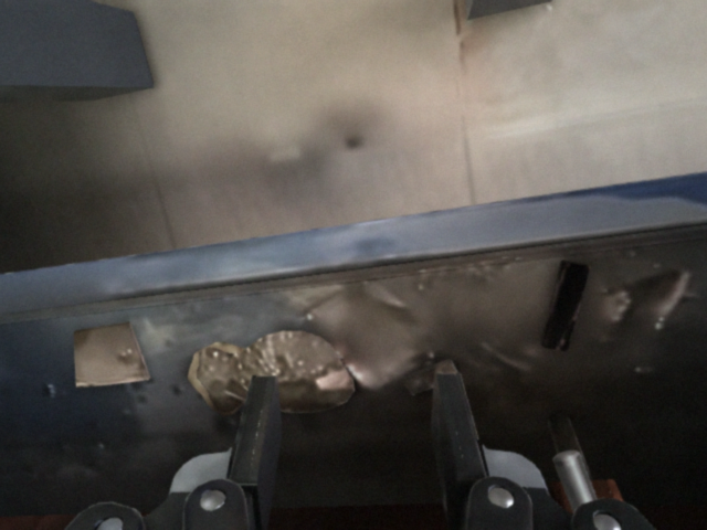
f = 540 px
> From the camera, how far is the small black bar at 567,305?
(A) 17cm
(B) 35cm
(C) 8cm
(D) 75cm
B
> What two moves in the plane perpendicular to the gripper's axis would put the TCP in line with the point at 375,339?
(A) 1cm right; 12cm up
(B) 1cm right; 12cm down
B
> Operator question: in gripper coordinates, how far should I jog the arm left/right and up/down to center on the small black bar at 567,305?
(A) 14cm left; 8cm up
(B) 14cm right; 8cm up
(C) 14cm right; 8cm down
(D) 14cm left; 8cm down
C
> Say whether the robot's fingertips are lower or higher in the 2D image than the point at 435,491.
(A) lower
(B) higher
B
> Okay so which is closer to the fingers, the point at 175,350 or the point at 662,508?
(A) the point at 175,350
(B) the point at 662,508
B
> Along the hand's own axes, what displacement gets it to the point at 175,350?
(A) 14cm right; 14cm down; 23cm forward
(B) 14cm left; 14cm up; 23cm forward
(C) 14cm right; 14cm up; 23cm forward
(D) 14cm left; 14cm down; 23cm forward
D
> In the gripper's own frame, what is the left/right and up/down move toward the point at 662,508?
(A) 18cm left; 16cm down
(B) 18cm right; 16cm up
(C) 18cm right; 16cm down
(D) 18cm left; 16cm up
C
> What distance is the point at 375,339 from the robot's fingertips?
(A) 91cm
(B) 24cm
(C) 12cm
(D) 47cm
B
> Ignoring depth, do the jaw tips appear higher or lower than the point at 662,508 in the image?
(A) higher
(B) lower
A
